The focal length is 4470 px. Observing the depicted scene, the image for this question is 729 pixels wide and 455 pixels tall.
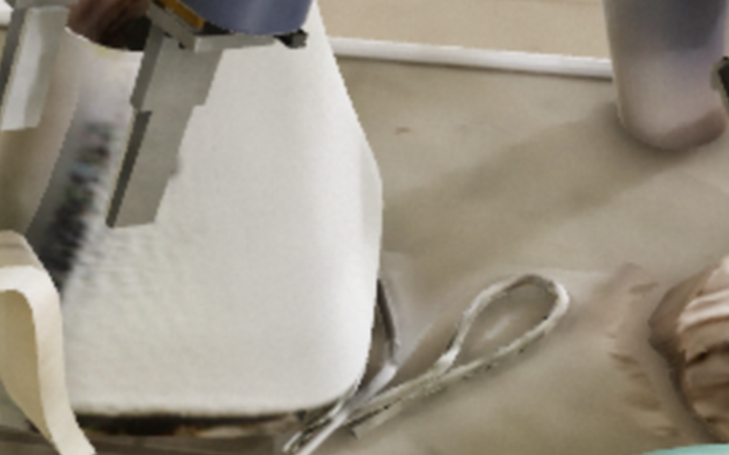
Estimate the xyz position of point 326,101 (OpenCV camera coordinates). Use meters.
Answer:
(-0.014, -0.047, 1.684)

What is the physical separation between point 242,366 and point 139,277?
0.176 ft

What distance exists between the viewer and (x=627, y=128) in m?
1.846

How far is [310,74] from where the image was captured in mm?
1660

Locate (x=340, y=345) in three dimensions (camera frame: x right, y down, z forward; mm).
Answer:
(-9, 45, 1692)

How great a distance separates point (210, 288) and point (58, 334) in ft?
0.244

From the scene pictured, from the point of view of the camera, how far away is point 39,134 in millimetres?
1648

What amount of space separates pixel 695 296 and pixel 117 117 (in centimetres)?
25.3

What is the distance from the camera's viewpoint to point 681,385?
1.727 meters

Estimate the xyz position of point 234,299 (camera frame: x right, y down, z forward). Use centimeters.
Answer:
(-4.8, 2.7, 166.3)

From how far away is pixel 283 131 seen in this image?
164.6cm

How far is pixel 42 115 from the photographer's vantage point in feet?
5.395

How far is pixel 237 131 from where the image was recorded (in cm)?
163.3

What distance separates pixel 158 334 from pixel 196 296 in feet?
0.072

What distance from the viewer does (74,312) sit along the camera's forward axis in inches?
65.65

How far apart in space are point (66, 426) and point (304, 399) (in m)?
0.099

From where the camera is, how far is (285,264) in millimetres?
1664
